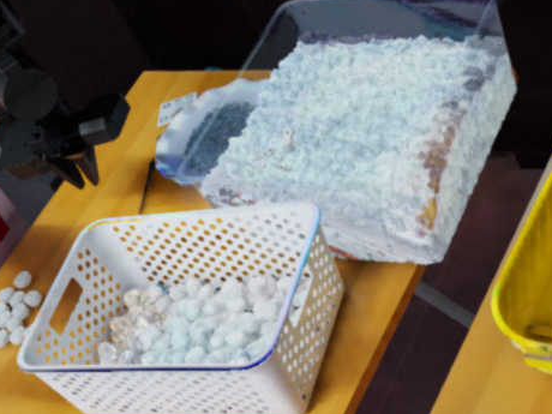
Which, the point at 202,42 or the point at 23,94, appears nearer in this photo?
the point at 23,94

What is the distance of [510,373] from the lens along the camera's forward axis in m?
1.097

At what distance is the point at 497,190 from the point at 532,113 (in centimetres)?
16.2

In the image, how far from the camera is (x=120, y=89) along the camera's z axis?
7.954 feet

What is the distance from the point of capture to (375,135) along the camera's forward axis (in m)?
1.286

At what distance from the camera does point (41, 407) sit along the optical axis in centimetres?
133.3

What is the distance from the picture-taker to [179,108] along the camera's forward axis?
1635 mm

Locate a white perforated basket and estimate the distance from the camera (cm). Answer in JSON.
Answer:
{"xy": [275, 382], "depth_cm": 111.4}

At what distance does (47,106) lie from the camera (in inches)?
48.76

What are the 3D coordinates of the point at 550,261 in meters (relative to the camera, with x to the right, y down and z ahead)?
(0.257, 0.051, 1.122)

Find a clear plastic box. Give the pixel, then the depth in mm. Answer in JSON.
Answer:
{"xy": [406, 228], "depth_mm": 1193}

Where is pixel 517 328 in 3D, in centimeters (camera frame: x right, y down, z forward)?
(21.7, 10.9, 107.3)

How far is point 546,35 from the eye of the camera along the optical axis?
5.805ft

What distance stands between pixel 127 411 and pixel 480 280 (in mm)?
799

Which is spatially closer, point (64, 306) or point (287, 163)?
point (287, 163)

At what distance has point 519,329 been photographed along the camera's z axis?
1076mm

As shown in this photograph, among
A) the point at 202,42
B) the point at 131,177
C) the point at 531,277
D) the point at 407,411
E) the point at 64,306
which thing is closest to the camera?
the point at 531,277

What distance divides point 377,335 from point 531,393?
182 mm

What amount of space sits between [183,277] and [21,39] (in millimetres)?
333
